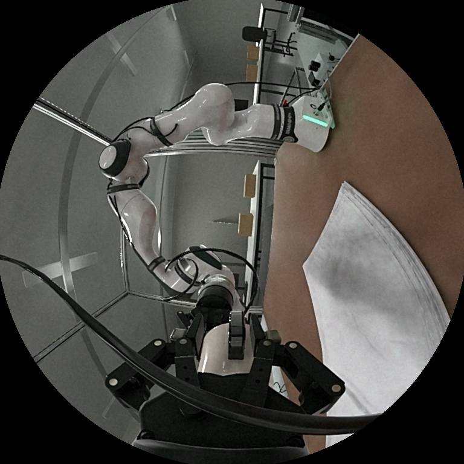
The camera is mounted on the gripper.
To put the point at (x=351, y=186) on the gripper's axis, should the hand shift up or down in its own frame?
up
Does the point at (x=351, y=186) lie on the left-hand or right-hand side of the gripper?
right
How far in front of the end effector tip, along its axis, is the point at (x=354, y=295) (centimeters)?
10.8 cm
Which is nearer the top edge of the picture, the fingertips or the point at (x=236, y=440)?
the fingertips
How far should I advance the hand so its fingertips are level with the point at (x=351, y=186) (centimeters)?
17.5 cm
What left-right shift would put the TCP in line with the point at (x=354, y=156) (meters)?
0.297 m to the right
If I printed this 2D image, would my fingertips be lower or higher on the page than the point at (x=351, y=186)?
lower
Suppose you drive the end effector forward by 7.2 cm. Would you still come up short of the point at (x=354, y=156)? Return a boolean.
true
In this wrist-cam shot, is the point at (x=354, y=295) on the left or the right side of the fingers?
right
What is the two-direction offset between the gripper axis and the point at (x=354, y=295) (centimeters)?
26.4 cm to the right, then 5.3 cm down
